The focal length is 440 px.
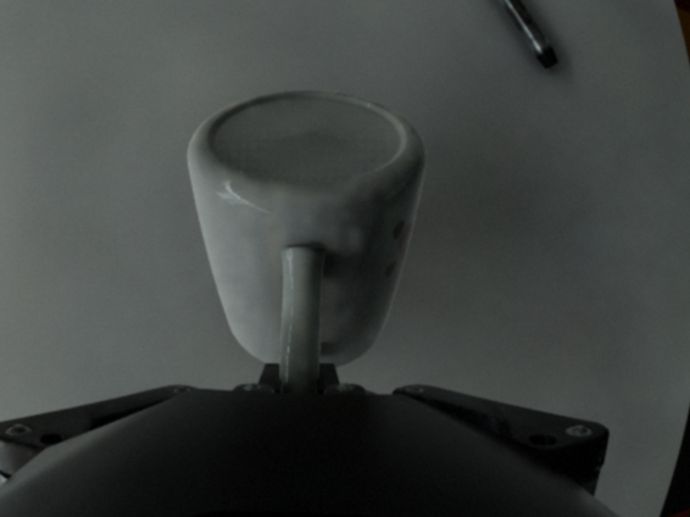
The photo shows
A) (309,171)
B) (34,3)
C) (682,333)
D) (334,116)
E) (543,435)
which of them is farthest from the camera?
(682,333)

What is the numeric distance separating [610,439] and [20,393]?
0.462 meters

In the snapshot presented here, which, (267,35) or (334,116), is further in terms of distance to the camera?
(267,35)

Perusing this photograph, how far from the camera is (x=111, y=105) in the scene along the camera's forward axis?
0.258 meters

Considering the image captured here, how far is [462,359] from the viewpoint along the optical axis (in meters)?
0.284

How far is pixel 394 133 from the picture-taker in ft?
0.568

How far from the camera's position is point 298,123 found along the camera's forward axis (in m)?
0.175

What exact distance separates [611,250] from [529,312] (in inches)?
3.40

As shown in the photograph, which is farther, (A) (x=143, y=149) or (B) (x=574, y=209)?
(B) (x=574, y=209)

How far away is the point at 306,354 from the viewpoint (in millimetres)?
136

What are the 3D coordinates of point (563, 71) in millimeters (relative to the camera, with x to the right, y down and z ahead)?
(170, -142, 291)

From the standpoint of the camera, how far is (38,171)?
9.95 inches

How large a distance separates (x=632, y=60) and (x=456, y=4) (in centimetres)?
16.5

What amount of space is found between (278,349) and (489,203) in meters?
0.174

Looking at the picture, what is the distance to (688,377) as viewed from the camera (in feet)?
1.013

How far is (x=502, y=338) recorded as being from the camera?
0.942ft

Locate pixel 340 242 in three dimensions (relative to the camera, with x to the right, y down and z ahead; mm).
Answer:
(-1, -6, 148)

